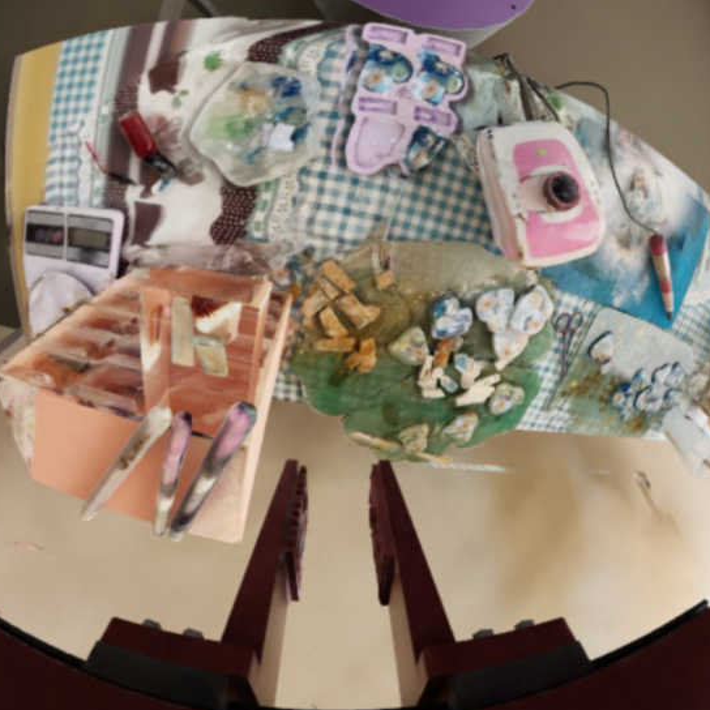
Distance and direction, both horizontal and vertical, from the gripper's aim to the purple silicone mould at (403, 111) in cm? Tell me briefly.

I'd say 6.2 centimeters right and 22.6 centimeters up.

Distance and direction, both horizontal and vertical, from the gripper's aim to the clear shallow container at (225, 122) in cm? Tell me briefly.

I'd say 10.8 centimeters left and 22.0 centimeters up.

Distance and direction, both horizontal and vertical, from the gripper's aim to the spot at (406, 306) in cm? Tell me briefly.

I'd say 7.4 centimeters right and 3.1 centimeters up.

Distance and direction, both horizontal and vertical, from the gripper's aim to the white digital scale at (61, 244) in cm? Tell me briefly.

I'd say 32.0 centimeters left and 11.9 centimeters up.

